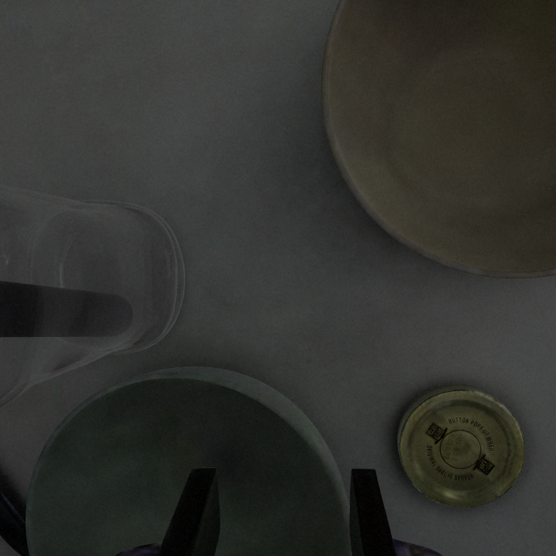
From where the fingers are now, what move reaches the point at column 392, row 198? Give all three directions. Should be 1.9 in to the right, 3.2 in up and 4.5 in forward.
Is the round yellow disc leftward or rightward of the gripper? Right, judging by the image.
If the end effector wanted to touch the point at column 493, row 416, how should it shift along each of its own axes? The fingertips will meet the point at column 493, row 416 after a gripper-frame move of 4.1 in to the right, 1.2 in down and 4.1 in forward.
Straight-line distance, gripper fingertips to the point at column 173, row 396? About 5.6 in straight-line.
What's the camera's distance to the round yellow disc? It's about 9.5 in away.
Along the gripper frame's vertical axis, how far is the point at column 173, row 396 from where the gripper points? The gripper's vertical error to the point at column 173, row 396, expressed in its own frame, is 1.1 in down.
